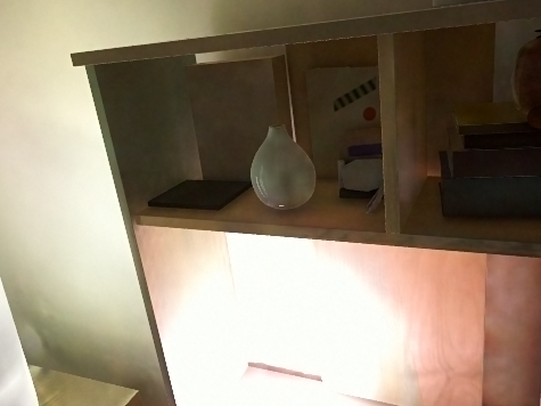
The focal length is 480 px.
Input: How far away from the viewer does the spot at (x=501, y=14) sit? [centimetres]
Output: Around 42.1 centimetres
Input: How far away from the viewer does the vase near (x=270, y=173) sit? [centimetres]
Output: Around 64.8 centimetres
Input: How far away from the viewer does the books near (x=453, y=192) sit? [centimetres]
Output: Around 58.1 centimetres
